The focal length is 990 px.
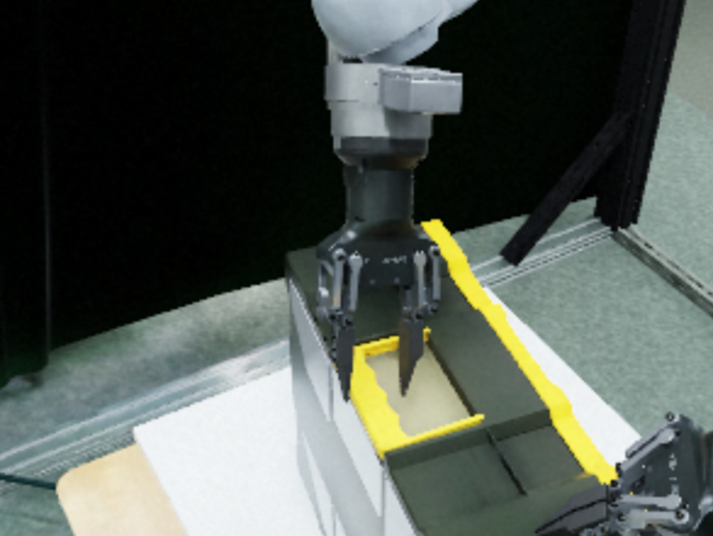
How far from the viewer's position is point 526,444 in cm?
73.4

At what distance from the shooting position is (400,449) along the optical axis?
0.718 m

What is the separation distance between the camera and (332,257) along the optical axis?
2.345 feet

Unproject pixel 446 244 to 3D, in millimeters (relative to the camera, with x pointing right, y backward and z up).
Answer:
(84, -905, 22)

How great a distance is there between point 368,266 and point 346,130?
102 mm

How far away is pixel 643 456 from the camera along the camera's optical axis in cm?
61.6

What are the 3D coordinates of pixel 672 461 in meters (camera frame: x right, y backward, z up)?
(0.197, -0.604, -0.120)

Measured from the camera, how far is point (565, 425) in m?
0.745

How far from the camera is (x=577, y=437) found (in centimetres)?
73.6

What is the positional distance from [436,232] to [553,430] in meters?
0.246

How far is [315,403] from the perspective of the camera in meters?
0.915

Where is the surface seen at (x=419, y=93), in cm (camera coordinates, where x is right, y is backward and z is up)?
(4.2, -64.2, 11.4)

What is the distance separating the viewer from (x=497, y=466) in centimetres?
71.6

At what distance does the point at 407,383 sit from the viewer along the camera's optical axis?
0.766 meters

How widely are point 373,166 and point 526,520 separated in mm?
268
